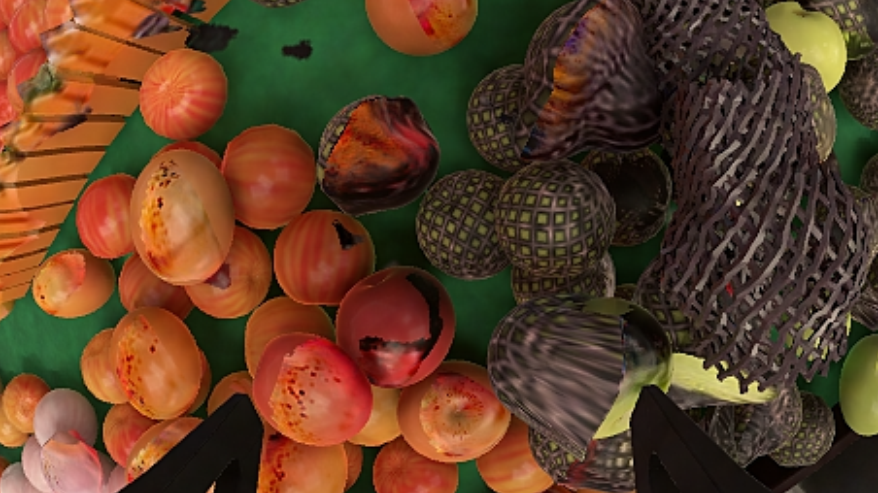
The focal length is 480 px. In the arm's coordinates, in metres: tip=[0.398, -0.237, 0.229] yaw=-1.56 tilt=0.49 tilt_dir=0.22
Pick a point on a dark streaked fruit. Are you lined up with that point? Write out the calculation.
Dark streaked fruit: at (577, 379)
Where the gripper would land: (495, 267)
Error right in the image ≈ 0.039 m
Error up in the image ≈ -0.020 m
Image right, in the arm's axes = (cos(yaw), sin(yaw)) = (cos(-1.56), sin(-1.56)) = (0.011, -1.000)
Image up, in the arm's axes = (-sin(yaw), cos(yaw)) = (1.000, 0.011)
Move = error right · image right + error up · image up = 0.039 · (0.011, -1.000) + (-0.020) · (1.000, 0.011) = (-0.020, -0.039) m
New position = tip + move = (0.398, -0.237) + (-0.020, -0.039) = (0.378, -0.276) m
Length of the move = √((-0.020)² + (-0.039)²) = 0.044 m
Lined up (within 0.02 m)? 0.044 ≥ 0.02, so no
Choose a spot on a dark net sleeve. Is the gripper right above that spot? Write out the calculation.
Dark net sleeve: at (752, 16)
Where the gripper would land: (495, 267)
Error right in the image ≈ 0.118 m
Error up in the image ≈ 0.133 m
Image right, in the arm's axes = (cos(yaw), sin(yaw)) = (cos(-1.56), sin(-1.56)) = (0.011, -1.000)
Image up, in the arm's axes = (-sin(yaw), cos(yaw)) = (1.000, 0.011)
Move = error right · image right + error up · image up = 0.118 · (0.011, -1.000) + 0.133 · (1.000, 0.011) = (0.134, -0.117) m
New position = tip + move = (0.398, -0.237) + (0.134, -0.117) = (0.532, -0.354) m
Length of the move = √(0.134² + (-0.117)²) = 0.178 m
Lined up (within 0.02 m)? 0.178 ≥ 0.02, so no
